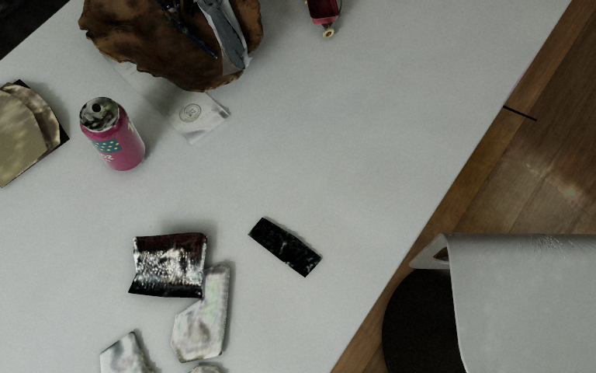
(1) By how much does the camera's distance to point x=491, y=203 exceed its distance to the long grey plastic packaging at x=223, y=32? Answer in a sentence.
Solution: The depth offset of point x=491, y=203 relative to the long grey plastic packaging at x=223, y=32 is 28.1 inches.
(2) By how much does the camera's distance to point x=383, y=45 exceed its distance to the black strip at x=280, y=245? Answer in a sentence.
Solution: The depth offset of point x=383, y=45 relative to the black strip at x=280, y=245 is 6.1 inches.
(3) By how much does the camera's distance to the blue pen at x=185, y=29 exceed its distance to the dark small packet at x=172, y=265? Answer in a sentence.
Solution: The depth offset of the blue pen at x=185, y=29 relative to the dark small packet at x=172, y=265 is 6.9 inches.
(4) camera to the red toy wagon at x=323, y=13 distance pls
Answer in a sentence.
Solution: From the lens, the red toy wagon at x=323, y=13 is about 36.8 inches away.
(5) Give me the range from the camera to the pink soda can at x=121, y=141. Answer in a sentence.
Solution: The pink soda can at x=121, y=141 lies at roughly 29.9 inches from the camera.
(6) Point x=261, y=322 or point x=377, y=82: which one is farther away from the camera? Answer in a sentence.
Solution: Ranking point x=261, y=322 and point x=377, y=82 by depth, the farther comes out as point x=377, y=82.
